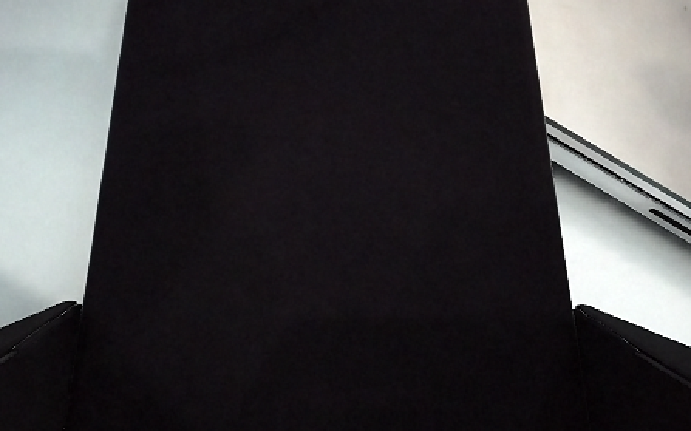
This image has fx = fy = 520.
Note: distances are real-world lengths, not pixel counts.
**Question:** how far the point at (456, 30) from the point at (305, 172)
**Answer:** approximately 42mm

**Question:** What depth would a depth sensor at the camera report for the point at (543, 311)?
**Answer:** approximately 84mm

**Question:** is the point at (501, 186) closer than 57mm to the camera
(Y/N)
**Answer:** N

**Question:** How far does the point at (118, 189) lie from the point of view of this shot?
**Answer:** approximately 89mm

